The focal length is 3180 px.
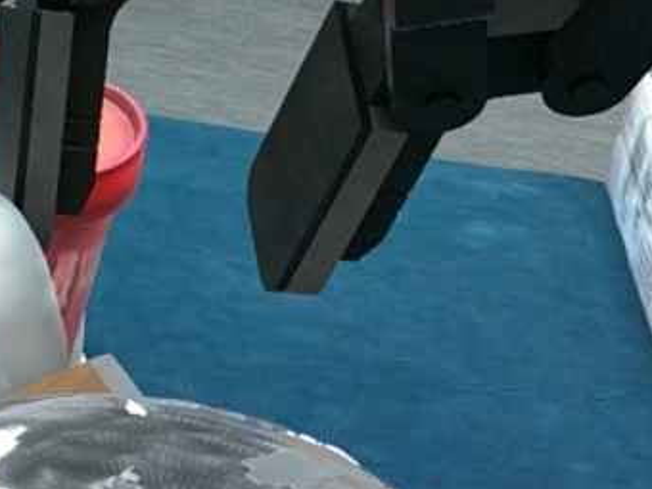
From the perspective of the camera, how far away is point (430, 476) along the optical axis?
37.24 inches

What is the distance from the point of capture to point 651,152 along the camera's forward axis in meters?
1.153

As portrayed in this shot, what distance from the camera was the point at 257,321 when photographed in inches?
40.71

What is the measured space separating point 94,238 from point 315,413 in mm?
188

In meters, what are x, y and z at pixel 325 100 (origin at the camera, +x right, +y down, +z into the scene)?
(0.000, -0.019, 0.416)

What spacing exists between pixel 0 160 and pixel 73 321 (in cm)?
32.0

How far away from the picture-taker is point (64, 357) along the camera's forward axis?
43.2 cm

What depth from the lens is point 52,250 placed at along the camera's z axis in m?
0.785

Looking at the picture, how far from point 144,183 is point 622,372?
0.193 m

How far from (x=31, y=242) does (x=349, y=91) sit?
7.6cm

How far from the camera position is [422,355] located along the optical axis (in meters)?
1.035

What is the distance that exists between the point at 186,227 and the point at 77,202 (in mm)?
611

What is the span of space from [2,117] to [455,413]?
1.685 feet

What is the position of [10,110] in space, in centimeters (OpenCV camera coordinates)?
(-4.9, -2.1, 49.1)

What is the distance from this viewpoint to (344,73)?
0.410 m

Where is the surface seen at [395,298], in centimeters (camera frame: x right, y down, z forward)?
(2.4, 1.8, 107.9)

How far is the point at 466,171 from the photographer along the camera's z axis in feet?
4.008

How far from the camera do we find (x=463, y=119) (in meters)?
0.403
